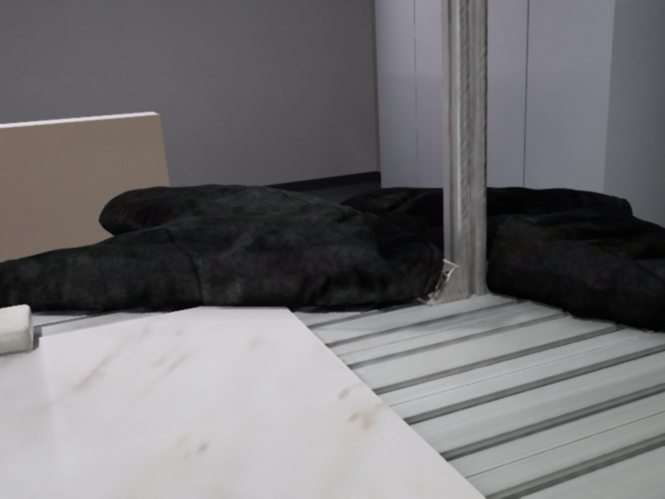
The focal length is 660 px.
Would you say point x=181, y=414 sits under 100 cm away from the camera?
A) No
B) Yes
B
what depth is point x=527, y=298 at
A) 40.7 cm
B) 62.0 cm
B
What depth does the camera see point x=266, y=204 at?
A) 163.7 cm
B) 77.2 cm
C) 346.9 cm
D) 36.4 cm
B
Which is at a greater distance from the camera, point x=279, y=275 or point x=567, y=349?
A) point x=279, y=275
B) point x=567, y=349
A
